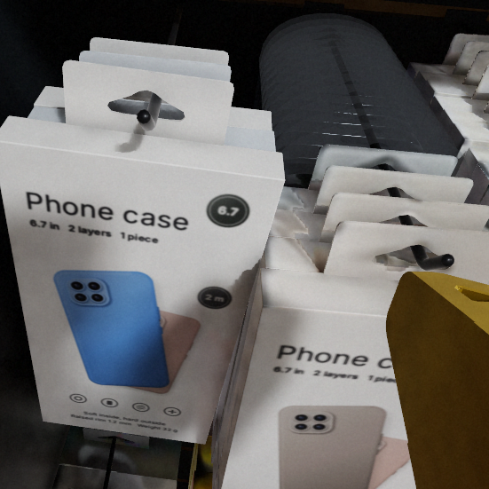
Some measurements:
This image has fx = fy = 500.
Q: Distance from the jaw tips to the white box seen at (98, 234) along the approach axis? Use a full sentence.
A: The axial distance from the jaws to the white box seen at (98, 234) is 0.070 meters.
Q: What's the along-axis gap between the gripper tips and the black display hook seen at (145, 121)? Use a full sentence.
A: Moving straight along its axis, the tool tip reaches the level of the black display hook seen at (145, 121) after 0.050 meters.
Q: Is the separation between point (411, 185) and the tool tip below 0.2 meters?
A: Yes
